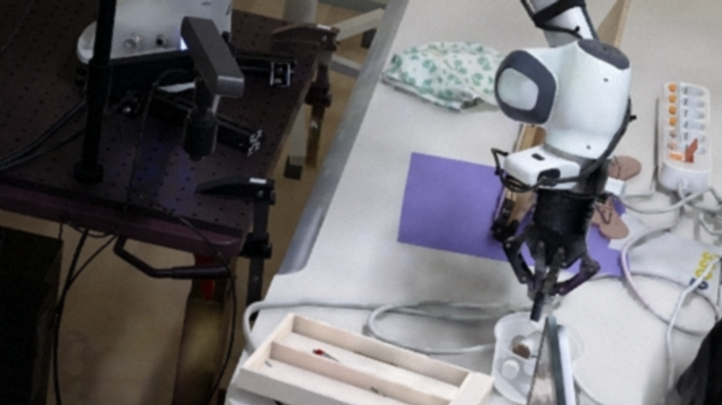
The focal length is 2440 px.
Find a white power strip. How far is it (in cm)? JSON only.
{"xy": [684, 135], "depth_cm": 372.9}
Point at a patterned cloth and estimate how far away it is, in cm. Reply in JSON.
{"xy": [458, 79], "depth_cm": 373.5}
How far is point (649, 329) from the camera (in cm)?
331.9
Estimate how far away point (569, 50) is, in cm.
299.7
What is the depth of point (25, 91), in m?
3.466
